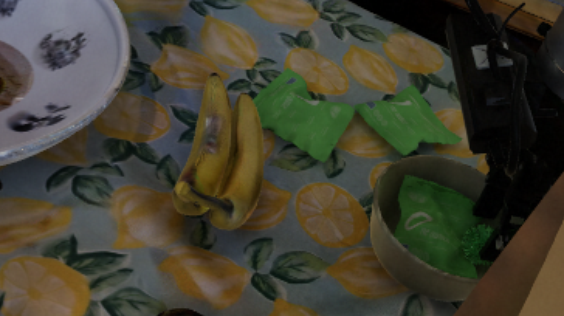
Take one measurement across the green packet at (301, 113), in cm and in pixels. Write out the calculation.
True size ~ 9.6 cm
Edges: (262, 89), (339, 136)
Size in pixels = sqrt((339 - 262)**2 + (136 - 89)**2) = 90 px
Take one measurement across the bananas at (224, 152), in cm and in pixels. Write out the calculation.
True size ~ 6.7 cm
Edges: (193, 143), (263, 165)
Size in pixels = sqrt((263 - 193)**2 + (165 - 143)**2) = 73 px
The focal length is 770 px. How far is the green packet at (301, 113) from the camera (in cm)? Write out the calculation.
Depth = focal length * true size / size in pixels = 770 * 9.6 / 90 = 82.1 cm
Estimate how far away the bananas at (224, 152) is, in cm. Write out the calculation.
Depth = focal length * true size / size in pixels = 770 * 6.7 / 73 = 70.7 cm
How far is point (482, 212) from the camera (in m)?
0.704
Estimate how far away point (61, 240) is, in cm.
64.1
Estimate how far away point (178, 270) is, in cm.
63.9
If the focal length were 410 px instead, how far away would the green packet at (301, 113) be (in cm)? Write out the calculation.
Depth = focal length * true size / size in pixels = 410 * 9.6 / 90 = 43.7 cm
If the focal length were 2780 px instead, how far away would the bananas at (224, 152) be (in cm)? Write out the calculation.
Depth = focal length * true size / size in pixels = 2780 * 6.7 / 73 = 255.2 cm
